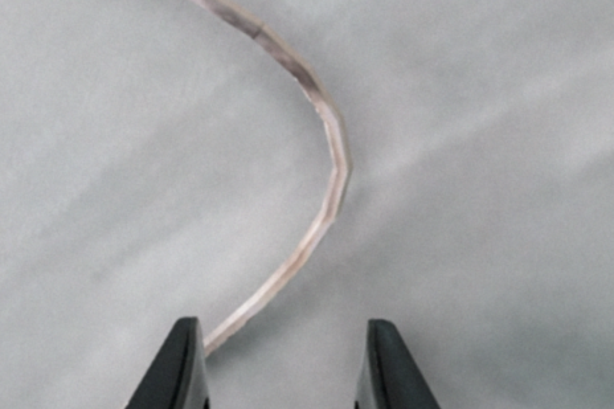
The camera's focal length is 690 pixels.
After a 4 cm push forward along its pointing axis, is the end effector still shy of the spot at (x=342, y=156)? Answer yes or no.
no
Quick one: fingertip distance to the spot at (x=212, y=5)? (in cm) Reply in plain English.
Straight-line range from the fingertips to the spot at (x=212, y=5): 5.4 cm.
I need to line up with the spot at (x=342, y=156). How far sideways? (in cm) Answer in a sentence.
The side-to-side move that centers the gripper on the spot at (x=342, y=156) is 1.0 cm to the right.
